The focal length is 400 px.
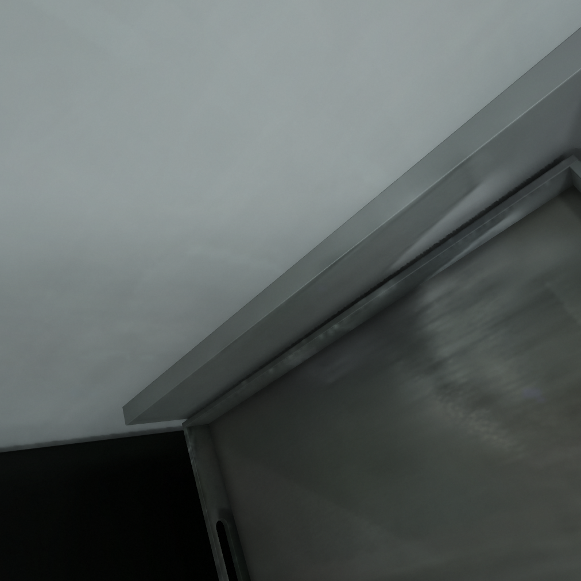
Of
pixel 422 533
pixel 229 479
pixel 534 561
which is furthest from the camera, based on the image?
pixel 229 479

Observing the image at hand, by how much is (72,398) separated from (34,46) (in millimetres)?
287

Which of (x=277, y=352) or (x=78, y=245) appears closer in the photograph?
(x=78, y=245)

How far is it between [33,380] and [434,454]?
293mm

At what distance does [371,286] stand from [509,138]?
0.139 metres

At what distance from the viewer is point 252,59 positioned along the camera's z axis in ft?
0.489

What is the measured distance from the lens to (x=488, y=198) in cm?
26.6

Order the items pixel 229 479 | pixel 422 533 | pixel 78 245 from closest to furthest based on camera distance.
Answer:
pixel 78 245 → pixel 422 533 → pixel 229 479

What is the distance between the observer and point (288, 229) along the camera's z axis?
0.247m

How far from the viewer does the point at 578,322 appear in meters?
0.254

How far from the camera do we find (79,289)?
0.223m

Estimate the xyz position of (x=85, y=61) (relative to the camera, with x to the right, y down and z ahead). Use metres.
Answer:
(-0.066, -0.074, 0.130)

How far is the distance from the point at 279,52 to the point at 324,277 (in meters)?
0.151

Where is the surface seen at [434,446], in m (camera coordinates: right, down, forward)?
(0.106, 0.115, 0.295)

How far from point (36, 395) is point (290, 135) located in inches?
10.82

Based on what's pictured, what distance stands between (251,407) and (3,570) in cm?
23.1

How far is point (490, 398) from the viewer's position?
10.94 inches

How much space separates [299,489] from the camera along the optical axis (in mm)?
361

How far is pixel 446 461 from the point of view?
0.947 feet

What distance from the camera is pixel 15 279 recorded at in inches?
7.82

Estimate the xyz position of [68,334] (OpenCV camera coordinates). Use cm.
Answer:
(-14.0, 2.8, 25.5)

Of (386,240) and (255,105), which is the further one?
(386,240)

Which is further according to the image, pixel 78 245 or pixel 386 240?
pixel 386 240
